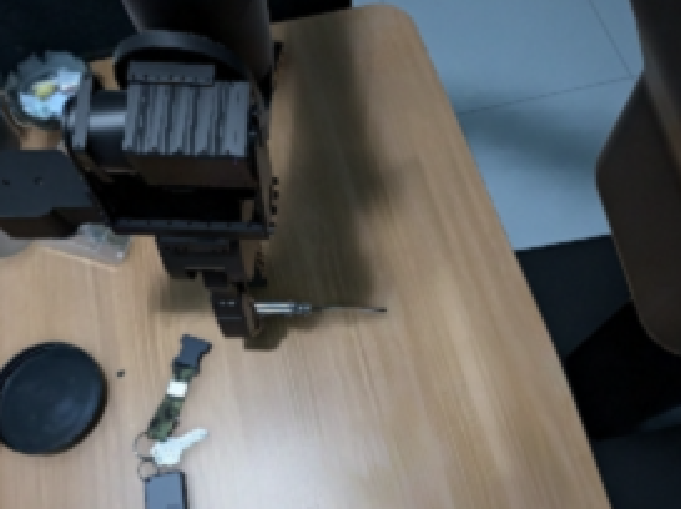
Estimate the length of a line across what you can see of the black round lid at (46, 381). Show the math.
Physical span: about 10.5 cm
Opposite edges: (46, 341), (46, 455)
Apparent span = 455 - 341 = 114 px
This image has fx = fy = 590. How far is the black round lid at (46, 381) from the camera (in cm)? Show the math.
Depth = focal length * physical span / apparent span = 590 * 10.5 / 114 = 54.3 cm
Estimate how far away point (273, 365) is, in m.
0.55
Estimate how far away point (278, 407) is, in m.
0.54
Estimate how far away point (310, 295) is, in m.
0.57
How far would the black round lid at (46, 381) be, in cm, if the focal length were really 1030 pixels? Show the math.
Depth = focal length * physical span / apparent span = 1030 * 10.5 / 114 = 94.9 cm
